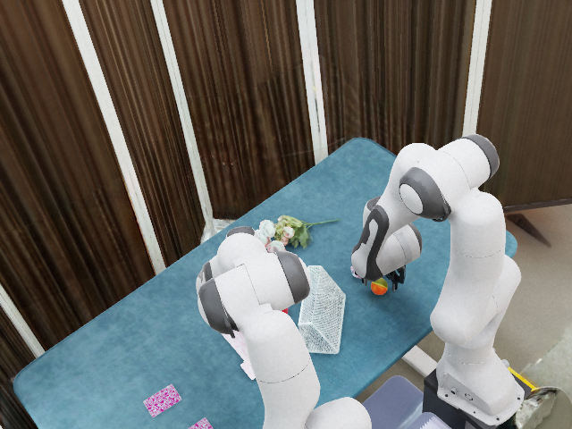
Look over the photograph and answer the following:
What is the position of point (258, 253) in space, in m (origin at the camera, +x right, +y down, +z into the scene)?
(-0.054, 0.076, 1.487)

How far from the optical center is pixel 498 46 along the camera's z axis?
247.1 centimetres

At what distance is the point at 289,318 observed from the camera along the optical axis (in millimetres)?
1383

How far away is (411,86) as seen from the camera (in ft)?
8.363

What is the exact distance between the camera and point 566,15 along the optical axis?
240.0cm

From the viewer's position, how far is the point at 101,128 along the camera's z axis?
6.662 feet

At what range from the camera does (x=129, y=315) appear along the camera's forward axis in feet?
7.157

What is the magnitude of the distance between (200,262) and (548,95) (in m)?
1.345

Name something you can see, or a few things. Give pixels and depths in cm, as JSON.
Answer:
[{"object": "white mesh holder", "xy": [317, 273], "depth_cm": 210.3}, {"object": "pink flower bouquet", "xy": [286, 235], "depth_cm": 224.8}]

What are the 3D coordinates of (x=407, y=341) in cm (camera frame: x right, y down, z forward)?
(32.8, 34.3, 203.5)

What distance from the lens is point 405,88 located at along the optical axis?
2548 millimetres

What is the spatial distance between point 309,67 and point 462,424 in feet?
3.857

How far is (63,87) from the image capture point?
6.275 feet

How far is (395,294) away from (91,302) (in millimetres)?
1032

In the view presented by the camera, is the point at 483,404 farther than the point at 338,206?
No

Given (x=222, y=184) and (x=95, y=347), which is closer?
(x=95, y=347)

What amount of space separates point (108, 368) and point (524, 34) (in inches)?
64.95

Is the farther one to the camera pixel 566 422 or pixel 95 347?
pixel 566 422
